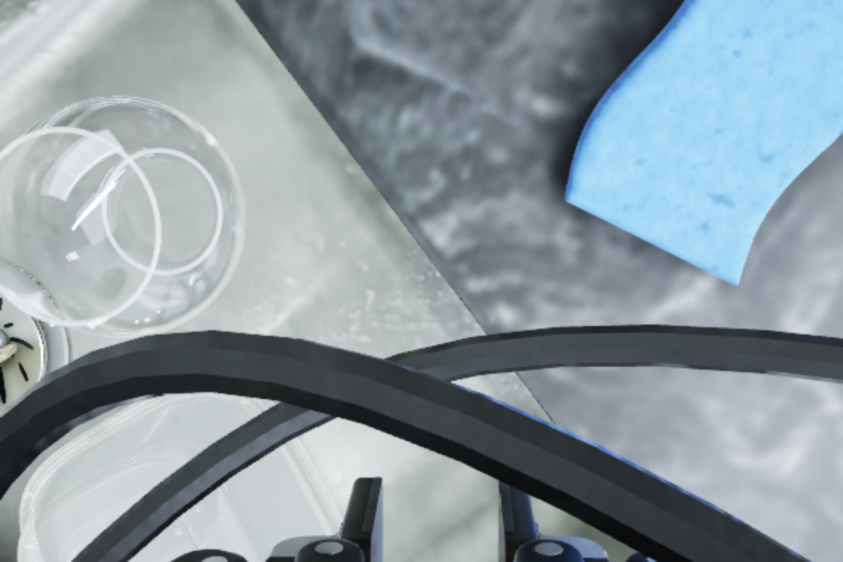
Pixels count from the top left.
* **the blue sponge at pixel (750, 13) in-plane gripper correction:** Right 9.9 cm / up 12.9 cm
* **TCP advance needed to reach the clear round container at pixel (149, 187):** 18.8 cm
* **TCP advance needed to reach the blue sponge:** 9.9 cm
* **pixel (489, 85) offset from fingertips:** Right 1.7 cm / up 11.0 cm / forward 14.1 cm
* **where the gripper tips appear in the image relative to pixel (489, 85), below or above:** Below
